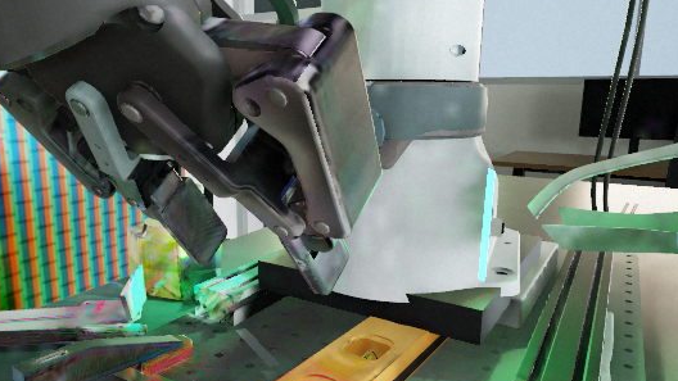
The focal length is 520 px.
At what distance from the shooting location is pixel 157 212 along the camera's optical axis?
0.678ft

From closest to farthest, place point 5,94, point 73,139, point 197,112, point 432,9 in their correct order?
point 197,112, point 5,94, point 73,139, point 432,9

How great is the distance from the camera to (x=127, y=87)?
0.138 m

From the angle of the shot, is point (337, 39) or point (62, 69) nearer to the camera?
point (337, 39)

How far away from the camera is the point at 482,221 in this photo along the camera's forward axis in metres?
0.344

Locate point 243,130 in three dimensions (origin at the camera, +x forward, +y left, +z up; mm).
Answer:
(1931, 361, 227)

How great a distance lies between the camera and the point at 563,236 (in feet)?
0.909

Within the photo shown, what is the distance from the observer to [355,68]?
0.131m

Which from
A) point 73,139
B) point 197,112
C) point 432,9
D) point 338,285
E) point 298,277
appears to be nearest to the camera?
point 197,112

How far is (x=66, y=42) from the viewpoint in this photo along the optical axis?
112 mm

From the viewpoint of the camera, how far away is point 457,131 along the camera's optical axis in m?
0.334

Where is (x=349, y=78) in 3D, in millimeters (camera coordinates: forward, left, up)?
(129, -3, 28)

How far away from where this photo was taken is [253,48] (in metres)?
0.122

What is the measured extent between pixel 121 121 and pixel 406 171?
0.204 m

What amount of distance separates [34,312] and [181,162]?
0.341 metres

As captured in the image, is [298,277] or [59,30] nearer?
[59,30]

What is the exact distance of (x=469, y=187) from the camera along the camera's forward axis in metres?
0.340

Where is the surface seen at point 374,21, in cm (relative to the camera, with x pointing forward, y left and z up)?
(32.1, -2.2, 10.4)

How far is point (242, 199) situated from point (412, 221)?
0.192 metres

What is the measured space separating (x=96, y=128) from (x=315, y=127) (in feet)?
0.265

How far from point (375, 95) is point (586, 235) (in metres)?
0.143

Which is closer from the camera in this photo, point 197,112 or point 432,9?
point 197,112

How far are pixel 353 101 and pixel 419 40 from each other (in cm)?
20.3
